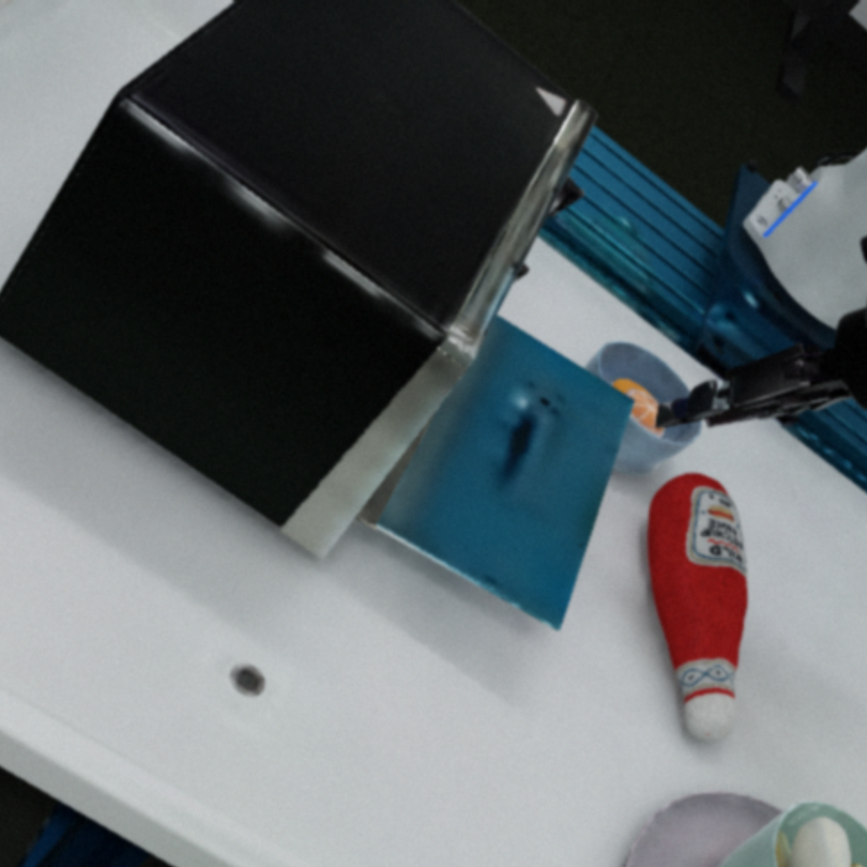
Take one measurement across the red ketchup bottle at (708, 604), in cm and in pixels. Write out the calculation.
Physical span ≈ 7.1 cm
Edge pixels: (656, 612), (747, 599)
Apparent span = √((747 - 656)² + (612 - 599)²) = 92 px
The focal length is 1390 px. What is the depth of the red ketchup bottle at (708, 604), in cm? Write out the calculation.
Depth = focal length × physical span / apparent span = 1390 × 7.1 / 92 = 107.3 cm
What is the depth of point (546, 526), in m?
0.981
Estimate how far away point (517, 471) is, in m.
1.004
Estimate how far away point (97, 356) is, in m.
0.826
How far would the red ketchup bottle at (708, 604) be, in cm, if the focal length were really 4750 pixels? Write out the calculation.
Depth = focal length × physical span / apparent span = 4750 × 7.1 / 92 = 366.6 cm
